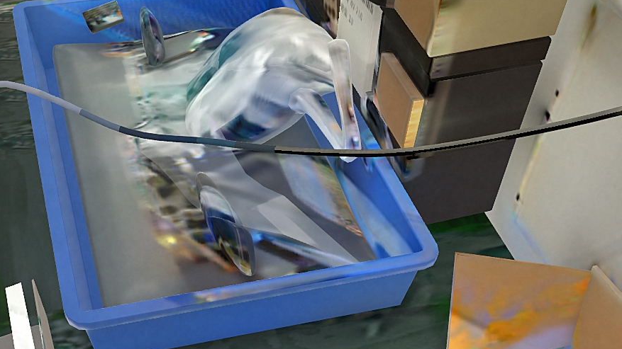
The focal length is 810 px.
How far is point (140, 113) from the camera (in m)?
0.786
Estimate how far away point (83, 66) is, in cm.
83.7
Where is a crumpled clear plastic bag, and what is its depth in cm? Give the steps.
Location: (256, 82)
Edges: (272, 137), (281, 7)
Size in pixels = √((281 - 272)² + (137 - 7)²) = 130 px
Actual size ≈ 13.1 cm
Distance from the camera = focal length × actual size / size in pixels = 810 × 13.1 / 130 = 81.6 cm
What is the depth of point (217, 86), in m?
0.766
